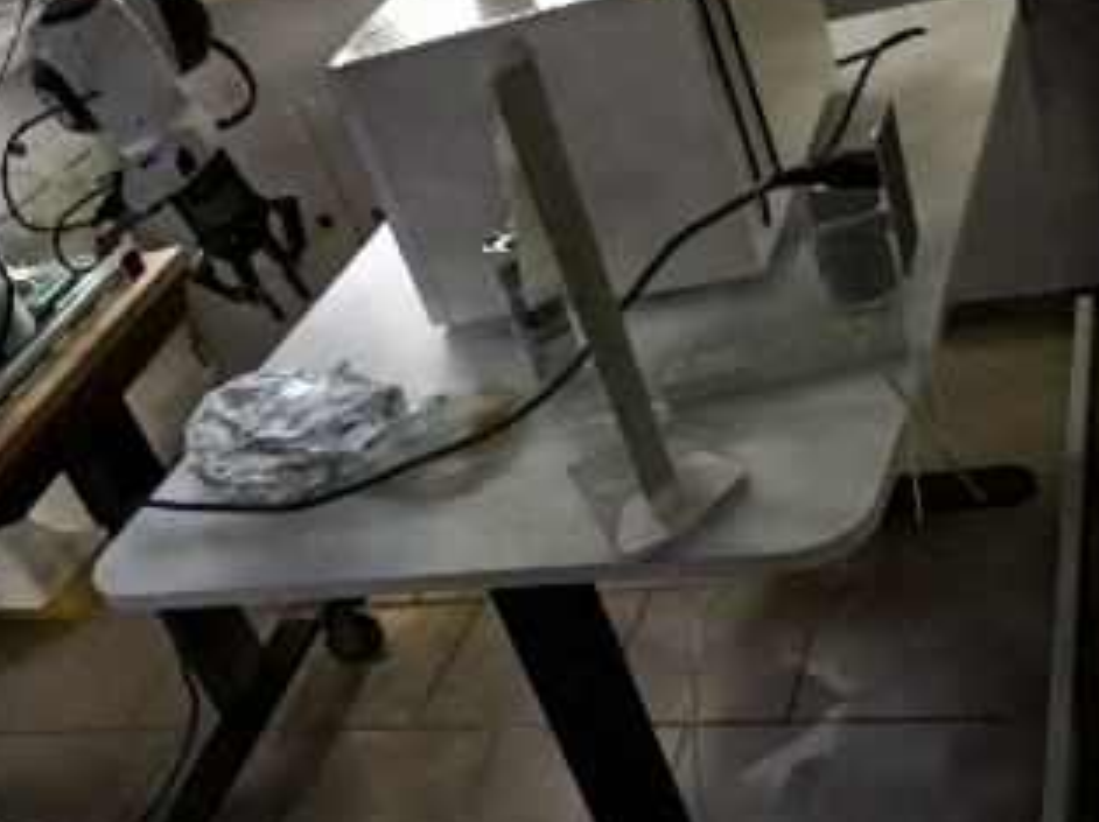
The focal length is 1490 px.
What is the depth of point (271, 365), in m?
1.718
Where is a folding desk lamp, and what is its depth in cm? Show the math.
Position in the image: (698, 484)
Edge pixels: (509, 42), (689, 534)
Span in the image = sqrt((689 - 509)^2 + (534 - 42)^2) = 524 px
Actual span ≈ 39.2 cm
Depth = focal length * actual span / span in the image = 1490 * 39.2 / 524 = 111.5 cm
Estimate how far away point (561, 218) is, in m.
1.076
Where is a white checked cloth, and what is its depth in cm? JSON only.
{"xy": [243, 428], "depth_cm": 159.0}
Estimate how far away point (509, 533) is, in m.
1.267
